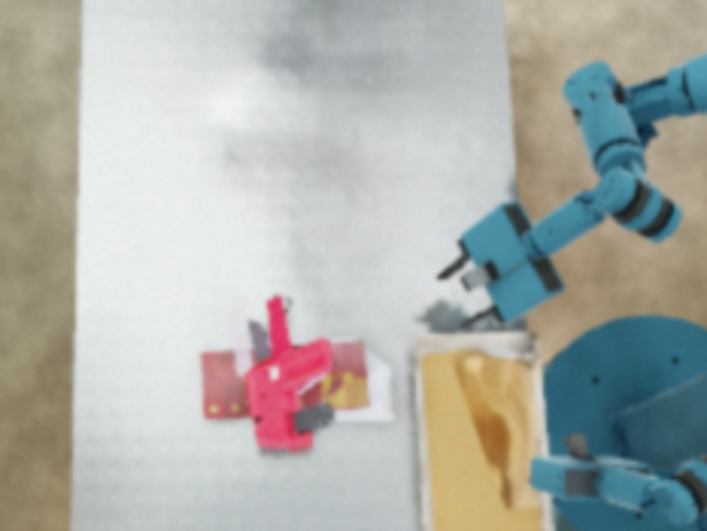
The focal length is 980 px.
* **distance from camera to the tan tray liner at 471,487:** 1.49 m
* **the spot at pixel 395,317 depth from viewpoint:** 1.60 m
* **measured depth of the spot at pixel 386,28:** 1.75 m
